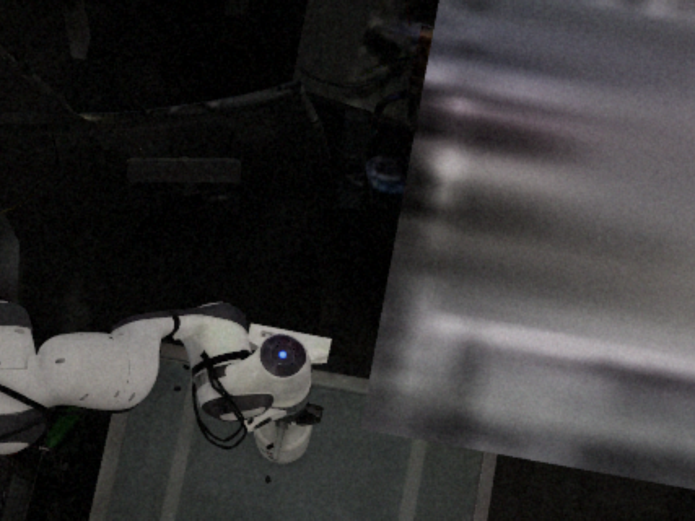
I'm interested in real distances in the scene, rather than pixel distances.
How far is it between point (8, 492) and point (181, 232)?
36.27 inches

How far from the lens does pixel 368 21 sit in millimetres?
4603

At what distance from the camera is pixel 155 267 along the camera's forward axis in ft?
14.614

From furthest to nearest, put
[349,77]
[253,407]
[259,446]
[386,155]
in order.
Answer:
1. [386,155]
2. [349,77]
3. [259,446]
4. [253,407]

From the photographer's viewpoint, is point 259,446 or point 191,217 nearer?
point 259,446

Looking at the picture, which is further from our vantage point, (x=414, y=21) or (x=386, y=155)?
(x=386, y=155)

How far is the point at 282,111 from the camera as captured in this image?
13.512ft

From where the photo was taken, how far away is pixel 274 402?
3404mm

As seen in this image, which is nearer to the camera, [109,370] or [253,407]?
[109,370]

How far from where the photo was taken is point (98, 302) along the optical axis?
4.902 meters

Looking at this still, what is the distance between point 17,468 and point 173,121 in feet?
2.267

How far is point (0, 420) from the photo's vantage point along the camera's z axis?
3.067m

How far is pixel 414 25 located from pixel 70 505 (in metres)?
1.258

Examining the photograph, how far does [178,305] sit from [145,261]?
0.118m

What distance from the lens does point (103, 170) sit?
14.448 feet

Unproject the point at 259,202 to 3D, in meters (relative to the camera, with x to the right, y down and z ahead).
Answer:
(-0.181, -0.119, 4.519)

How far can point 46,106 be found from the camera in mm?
3475

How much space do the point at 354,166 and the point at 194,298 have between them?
0.560 metres

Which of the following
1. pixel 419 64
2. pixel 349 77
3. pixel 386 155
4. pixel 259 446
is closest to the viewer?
pixel 259 446

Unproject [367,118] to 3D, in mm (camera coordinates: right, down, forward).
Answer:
(40, -295, 4561)

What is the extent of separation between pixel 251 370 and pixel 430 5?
1.518 metres

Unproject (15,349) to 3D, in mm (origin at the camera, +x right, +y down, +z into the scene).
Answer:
(-468, 125, 3099)

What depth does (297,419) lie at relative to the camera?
11.777ft
